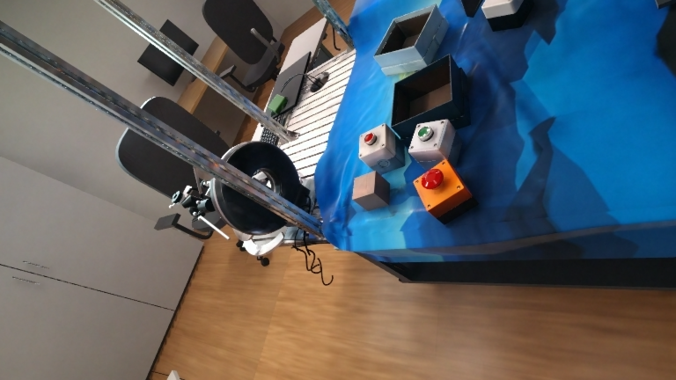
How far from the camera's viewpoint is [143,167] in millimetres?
1546

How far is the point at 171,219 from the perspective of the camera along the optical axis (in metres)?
1.790

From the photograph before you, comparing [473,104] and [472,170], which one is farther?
[473,104]

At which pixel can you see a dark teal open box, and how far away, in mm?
(428,92), 804 mm

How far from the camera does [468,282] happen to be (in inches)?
44.77

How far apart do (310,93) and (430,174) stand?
2.783ft

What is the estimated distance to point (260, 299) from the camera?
81.62 inches

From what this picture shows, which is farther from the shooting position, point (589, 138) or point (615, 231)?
point (589, 138)

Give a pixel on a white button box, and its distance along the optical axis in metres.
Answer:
(424,149), 0.628 metres

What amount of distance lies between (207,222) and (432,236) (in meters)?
0.729

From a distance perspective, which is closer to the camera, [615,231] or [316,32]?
[615,231]

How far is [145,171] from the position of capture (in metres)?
1.552

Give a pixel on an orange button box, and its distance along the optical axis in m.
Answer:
(438, 191), 0.568 m

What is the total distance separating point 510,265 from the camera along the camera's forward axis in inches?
42.17

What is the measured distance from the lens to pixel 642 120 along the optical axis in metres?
0.470

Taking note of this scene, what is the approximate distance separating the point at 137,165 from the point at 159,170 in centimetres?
10.2

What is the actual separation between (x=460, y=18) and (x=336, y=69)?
49.6 centimetres

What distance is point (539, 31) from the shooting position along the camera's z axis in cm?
67.7

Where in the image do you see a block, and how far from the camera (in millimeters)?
(367, 185), 706 millimeters

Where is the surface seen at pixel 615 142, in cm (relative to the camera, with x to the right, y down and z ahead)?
(40.9, -7.1, 47.9)

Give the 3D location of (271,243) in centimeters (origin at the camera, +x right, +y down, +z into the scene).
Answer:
(-19.2, 15.4, 94.1)
